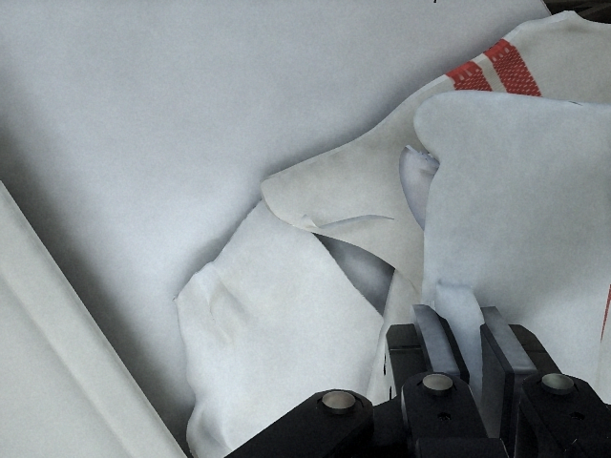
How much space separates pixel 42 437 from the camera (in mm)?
217

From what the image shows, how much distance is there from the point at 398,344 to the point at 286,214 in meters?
0.079

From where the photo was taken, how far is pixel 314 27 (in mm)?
213

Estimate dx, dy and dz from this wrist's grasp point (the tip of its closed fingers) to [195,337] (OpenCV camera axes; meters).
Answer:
(-0.072, 0.008, 0.061)

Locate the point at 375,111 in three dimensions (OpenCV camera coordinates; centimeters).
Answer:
(2.4, -4.0, 22.8)

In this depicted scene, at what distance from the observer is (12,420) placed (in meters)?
0.212

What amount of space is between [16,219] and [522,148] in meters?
0.124

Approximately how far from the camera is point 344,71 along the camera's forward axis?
8.67 inches

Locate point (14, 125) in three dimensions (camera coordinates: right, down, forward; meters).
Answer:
(-0.083, -0.030, 0.194)

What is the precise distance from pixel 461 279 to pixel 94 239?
0.115 metres

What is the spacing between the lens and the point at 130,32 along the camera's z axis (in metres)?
0.196

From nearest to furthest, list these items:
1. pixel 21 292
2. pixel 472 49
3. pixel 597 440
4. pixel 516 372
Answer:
1. pixel 597 440
2. pixel 516 372
3. pixel 21 292
4. pixel 472 49

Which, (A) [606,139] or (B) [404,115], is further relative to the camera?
(B) [404,115]

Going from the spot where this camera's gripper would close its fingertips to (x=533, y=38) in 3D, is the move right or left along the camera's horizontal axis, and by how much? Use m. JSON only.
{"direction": "right", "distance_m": 0.040}

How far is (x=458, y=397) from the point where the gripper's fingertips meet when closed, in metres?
0.050

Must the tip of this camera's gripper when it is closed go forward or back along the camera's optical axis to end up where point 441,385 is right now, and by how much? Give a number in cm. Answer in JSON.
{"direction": "back", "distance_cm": 4.8}

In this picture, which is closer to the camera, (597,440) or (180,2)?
(597,440)

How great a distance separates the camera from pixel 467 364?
147 millimetres

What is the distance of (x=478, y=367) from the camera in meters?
0.146

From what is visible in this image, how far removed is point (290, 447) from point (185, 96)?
0.130 meters

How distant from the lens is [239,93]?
0.694ft

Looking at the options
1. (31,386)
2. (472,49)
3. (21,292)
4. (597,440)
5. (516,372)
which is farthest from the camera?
(472,49)

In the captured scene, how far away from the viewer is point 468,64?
0.730 feet

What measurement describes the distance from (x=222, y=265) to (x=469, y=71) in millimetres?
102

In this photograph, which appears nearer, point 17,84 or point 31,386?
point 17,84

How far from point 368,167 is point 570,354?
3.33 inches

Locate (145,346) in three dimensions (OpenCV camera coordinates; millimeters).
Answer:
(-53, 39, 226)
